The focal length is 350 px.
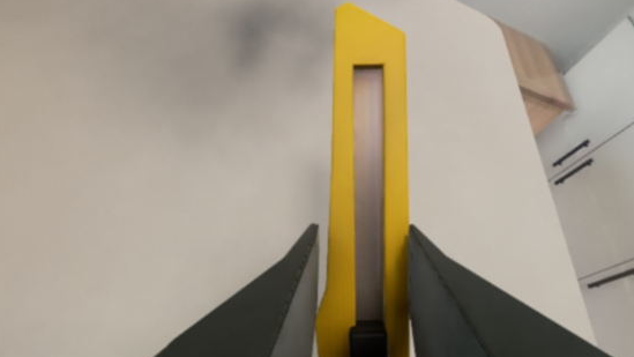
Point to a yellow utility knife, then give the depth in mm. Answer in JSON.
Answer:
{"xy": [373, 165], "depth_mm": 116}

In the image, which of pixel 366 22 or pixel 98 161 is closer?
pixel 366 22

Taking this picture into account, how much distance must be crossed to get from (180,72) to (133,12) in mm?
72

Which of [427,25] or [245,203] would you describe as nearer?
[245,203]

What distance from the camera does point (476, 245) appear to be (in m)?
0.28

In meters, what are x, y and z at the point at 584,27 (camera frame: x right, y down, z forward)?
(0.946, -0.529, 1.193)

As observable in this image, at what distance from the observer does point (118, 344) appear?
17.4cm

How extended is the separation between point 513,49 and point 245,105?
3.765ft

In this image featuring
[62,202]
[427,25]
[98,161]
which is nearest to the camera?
[62,202]

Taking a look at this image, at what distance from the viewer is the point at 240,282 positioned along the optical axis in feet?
0.68

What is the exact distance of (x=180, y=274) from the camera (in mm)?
201

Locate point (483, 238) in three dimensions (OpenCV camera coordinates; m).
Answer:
(0.145, 0.052, 0.287)

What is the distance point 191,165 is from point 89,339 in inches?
4.51

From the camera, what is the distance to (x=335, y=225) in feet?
0.37

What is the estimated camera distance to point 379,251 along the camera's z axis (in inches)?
4.57

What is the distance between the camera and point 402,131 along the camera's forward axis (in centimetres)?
11.1

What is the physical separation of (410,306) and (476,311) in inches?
1.75

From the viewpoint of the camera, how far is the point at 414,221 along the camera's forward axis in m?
0.28
